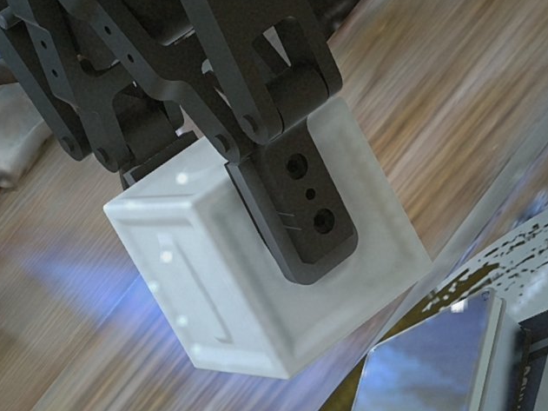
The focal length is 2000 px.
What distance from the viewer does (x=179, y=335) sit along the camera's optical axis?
545mm

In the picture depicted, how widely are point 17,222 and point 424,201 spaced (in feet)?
1.905

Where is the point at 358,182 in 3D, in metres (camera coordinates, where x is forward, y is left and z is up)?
(0.516, -0.022, 0.006)

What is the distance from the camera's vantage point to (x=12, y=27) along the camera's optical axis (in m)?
0.555

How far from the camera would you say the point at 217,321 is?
20.44 inches

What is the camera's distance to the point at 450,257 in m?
0.758

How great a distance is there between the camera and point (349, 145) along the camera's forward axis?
0.514 meters

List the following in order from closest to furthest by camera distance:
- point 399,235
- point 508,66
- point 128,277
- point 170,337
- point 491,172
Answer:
1. point 399,235
2. point 491,172
3. point 508,66
4. point 170,337
5. point 128,277

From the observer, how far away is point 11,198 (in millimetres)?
1389

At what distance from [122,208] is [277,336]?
5.6cm

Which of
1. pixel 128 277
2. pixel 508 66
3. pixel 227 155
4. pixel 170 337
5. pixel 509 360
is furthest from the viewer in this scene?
pixel 128 277

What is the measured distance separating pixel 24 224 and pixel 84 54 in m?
0.812

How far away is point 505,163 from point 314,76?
0.318 meters

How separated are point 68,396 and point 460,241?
10.40 inches

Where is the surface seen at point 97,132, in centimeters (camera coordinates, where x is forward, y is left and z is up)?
(54.2, 4.8, 2.0)

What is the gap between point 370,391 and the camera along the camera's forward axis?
60.2cm

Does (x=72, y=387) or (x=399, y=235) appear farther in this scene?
(x=72, y=387)

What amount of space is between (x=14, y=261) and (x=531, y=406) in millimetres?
757

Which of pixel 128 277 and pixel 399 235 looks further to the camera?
pixel 128 277

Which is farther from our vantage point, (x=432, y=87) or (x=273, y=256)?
(x=432, y=87)

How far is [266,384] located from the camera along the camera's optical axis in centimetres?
80.1

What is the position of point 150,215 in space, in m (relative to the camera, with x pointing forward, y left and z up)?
(0.513, 0.032, -0.003)

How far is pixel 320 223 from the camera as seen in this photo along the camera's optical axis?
19.68 inches
